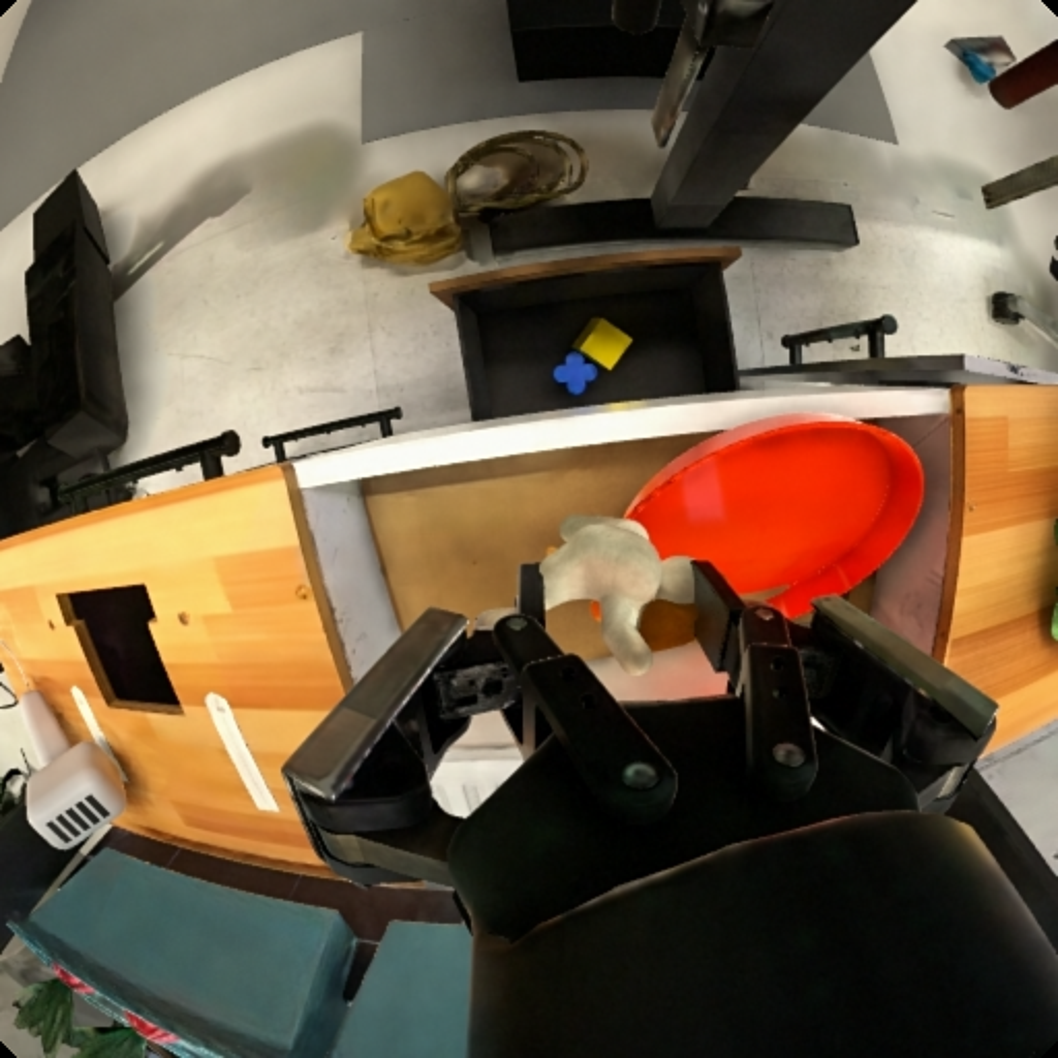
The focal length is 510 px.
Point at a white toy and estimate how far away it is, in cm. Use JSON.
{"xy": [631, 598], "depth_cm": 15.0}
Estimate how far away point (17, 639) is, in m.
0.263
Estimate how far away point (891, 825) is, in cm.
3.4
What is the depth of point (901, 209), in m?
0.607
